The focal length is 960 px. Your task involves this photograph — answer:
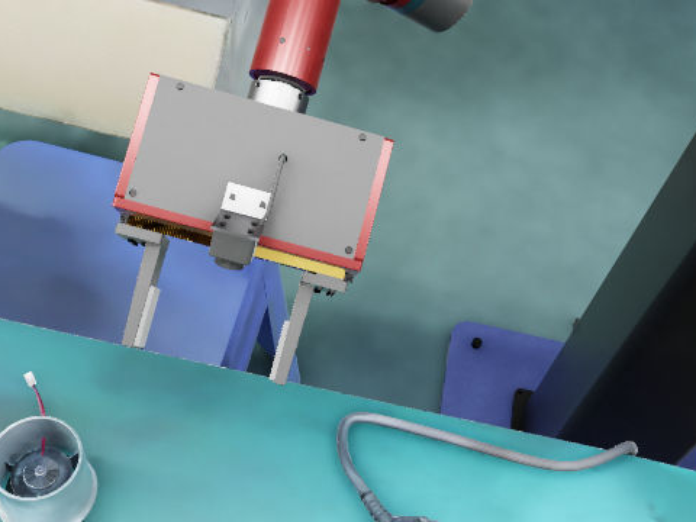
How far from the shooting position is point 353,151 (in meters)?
0.574

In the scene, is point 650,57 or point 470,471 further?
point 650,57

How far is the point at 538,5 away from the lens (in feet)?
6.813

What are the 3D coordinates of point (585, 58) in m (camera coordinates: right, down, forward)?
(0.498, -0.425, 1.997)

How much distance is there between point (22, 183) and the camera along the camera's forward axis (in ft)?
3.445

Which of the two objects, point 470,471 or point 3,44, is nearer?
point 470,471

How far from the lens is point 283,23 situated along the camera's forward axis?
58.0 cm

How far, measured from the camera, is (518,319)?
5.257ft

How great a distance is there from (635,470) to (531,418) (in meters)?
0.757

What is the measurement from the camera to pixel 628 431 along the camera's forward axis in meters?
1.168

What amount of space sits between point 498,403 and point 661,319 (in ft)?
1.793

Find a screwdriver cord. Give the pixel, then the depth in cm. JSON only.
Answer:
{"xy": [345, 460], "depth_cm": 63.0}

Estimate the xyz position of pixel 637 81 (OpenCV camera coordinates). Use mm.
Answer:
(603, -374, 1977)

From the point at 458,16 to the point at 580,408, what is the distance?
65.7 centimetres

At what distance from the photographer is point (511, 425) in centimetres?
146.1

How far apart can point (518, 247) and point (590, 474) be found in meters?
1.057

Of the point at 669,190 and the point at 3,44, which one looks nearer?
the point at 669,190

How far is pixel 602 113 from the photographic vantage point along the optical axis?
1.910 m
